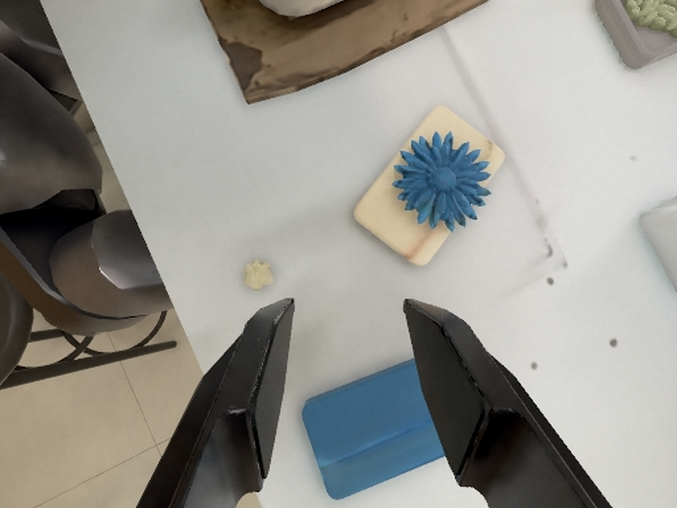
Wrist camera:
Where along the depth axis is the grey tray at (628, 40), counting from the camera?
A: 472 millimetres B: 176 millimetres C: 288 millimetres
B

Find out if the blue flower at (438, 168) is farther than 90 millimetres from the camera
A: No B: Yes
B

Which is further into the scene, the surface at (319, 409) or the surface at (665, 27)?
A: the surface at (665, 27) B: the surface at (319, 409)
A

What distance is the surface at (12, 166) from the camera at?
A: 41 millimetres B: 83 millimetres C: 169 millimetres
C

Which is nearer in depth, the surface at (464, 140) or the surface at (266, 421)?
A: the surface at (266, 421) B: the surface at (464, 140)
A

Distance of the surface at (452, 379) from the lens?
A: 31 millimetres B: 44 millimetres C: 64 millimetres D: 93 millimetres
C

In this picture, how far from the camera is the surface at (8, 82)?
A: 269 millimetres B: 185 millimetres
B

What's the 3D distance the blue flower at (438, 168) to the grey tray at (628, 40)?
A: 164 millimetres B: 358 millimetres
A

